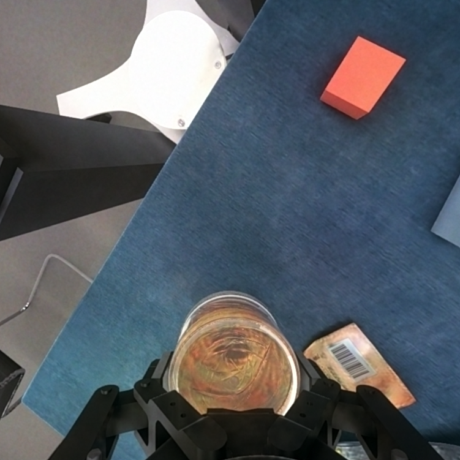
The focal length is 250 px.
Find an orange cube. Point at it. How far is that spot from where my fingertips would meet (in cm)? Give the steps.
Where the fingertips would meet: at (232, 361), depth: about 18.3 cm
Orange cube: at (367, 77), depth: about 17.3 cm
Ahead = object depth - fingertip depth = 17.3 - 18.3 = -1.0 cm
Right of the fingertips: about 9.2 cm
Down from the fingertips: about -19.9 cm
Distance = sqrt(ahead^2 + right^2 + down^2) = sqrt((-1.0)^2 + 9.2^2 + (-19.9)^2) = 21.9 cm
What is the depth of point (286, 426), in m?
0.094
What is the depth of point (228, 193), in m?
0.257
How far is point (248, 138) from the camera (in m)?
0.237
